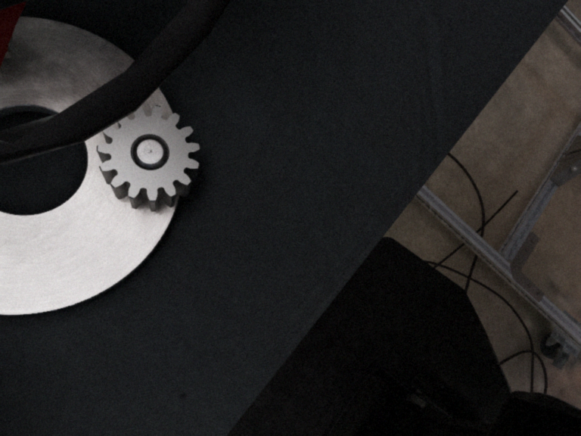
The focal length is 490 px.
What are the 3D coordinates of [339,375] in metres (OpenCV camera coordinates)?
(0.084, 0.270, 0.837)

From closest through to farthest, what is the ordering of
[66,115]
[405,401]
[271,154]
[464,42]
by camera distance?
[66,115] → [271,154] → [464,42] → [405,401]

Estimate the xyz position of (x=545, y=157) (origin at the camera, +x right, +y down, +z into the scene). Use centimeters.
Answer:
(74.1, -17.5, 141.8)

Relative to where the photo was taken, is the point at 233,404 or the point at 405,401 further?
the point at 405,401

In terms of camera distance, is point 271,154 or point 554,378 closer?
point 271,154

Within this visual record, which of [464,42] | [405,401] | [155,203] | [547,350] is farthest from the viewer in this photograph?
[547,350]

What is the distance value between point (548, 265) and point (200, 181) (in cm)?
136.3

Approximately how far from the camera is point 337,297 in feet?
2.823

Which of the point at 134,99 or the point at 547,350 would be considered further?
the point at 547,350

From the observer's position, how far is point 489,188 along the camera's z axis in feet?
4.438

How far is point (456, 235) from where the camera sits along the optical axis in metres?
1.186

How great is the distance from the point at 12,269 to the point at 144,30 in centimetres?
13.3

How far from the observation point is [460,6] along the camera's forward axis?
0.995 feet

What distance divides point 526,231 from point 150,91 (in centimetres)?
128.6

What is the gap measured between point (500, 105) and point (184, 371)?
1.405 metres

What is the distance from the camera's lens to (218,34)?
0.851 ft

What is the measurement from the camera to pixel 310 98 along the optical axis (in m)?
0.267

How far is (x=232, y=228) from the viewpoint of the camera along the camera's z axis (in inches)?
9.65

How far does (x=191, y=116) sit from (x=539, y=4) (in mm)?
242

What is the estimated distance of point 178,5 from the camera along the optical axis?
0.256m

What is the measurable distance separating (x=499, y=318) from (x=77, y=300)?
1283mm

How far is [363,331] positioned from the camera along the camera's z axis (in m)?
0.861

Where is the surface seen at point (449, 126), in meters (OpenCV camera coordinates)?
(0.094, -0.054, 0.288)
